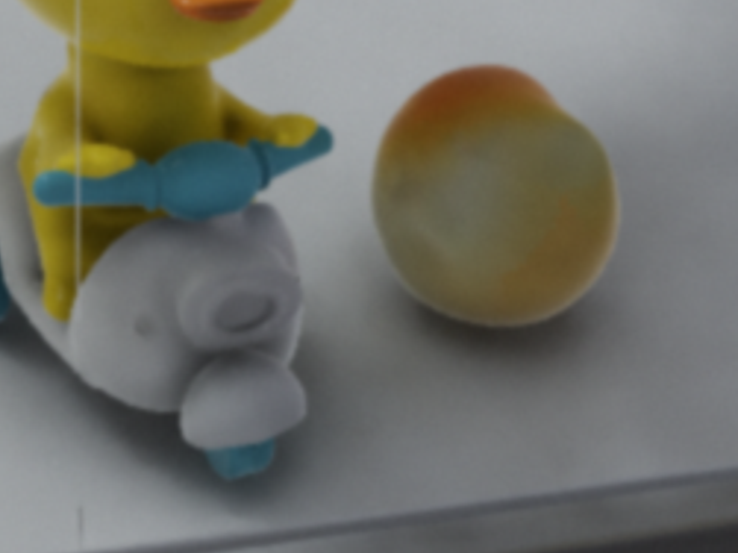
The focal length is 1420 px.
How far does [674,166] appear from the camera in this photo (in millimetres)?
379

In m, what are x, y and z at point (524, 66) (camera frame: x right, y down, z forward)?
(0.047, -0.064, 0.426)

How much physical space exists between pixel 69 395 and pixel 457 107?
0.092 meters

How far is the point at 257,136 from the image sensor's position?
261 mm

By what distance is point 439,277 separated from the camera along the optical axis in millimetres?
292

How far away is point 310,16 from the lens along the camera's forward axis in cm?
44.1

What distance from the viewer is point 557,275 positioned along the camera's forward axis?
0.934 feet

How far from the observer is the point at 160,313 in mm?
244

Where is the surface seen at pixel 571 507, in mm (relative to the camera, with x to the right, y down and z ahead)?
(38, 43, 265)

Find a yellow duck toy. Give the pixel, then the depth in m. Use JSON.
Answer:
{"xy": [192, 157], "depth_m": 0.241}

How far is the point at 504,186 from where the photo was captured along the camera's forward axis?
0.904ft

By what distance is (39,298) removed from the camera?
26.7 centimetres
